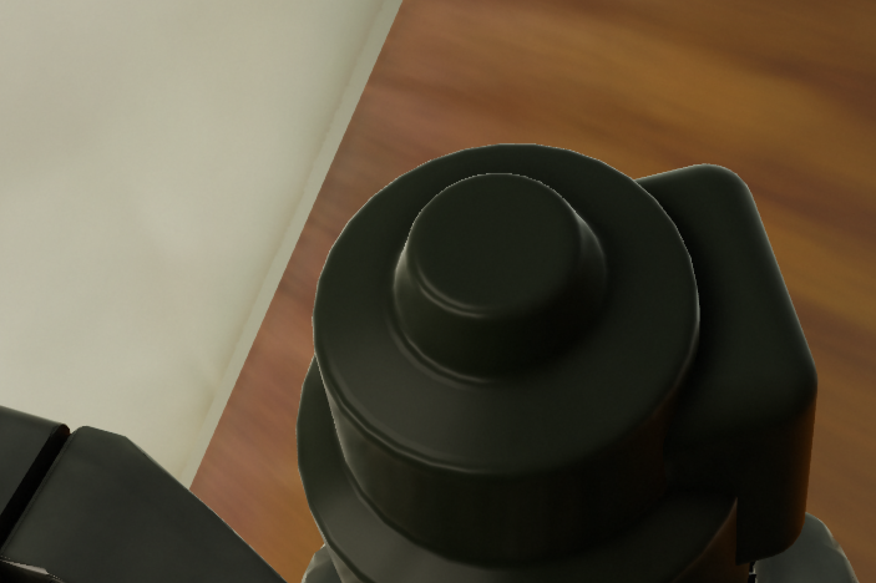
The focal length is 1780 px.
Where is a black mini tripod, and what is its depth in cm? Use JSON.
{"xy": [634, 467], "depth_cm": 6.5}
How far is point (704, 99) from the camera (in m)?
0.457
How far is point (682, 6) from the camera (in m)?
0.476
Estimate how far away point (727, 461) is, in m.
0.068
